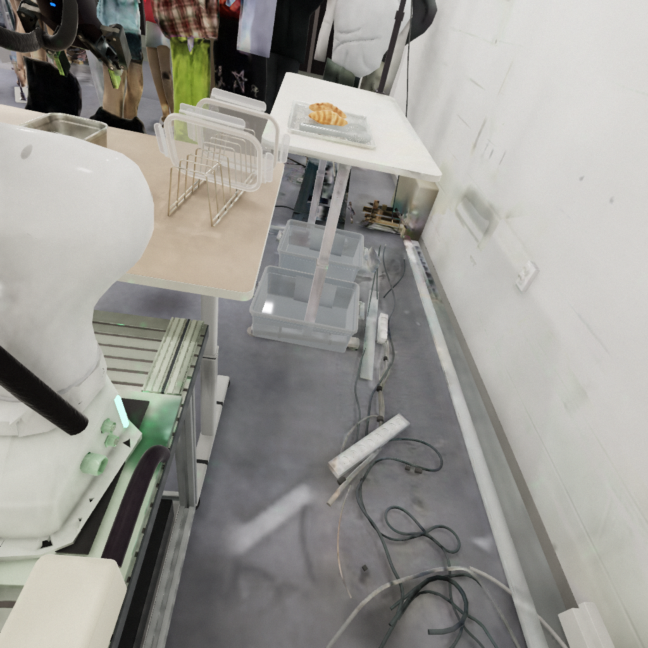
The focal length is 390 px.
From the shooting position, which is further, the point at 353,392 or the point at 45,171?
the point at 353,392

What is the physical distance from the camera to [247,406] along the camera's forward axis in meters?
1.540

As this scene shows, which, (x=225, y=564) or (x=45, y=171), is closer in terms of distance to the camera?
(x=45, y=171)

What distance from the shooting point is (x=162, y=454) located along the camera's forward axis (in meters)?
0.489

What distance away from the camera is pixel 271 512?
1.261m

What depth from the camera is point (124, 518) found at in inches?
16.05

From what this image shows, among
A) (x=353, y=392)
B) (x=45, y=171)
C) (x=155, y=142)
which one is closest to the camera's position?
(x=45, y=171)

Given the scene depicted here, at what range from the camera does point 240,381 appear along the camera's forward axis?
162.5cm

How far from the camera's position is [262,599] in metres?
1.084

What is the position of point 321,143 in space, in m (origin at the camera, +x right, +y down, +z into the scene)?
(-0.009, -0.593, 1.295)

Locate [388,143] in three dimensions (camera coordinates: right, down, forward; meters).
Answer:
(0.239, -0.665, 1.453)

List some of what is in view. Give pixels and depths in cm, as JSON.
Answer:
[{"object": "clear plastic lid", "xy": [232, 137], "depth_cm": 73.6}, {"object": "wire lid rack", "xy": [173, 204], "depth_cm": 75.1}]

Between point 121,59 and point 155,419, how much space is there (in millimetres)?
574

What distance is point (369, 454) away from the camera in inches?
57.94

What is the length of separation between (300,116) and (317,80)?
802mm

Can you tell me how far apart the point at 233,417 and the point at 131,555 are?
107.1 centimetres

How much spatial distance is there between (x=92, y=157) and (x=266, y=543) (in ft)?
3.919

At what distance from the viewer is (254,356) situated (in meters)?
1.741
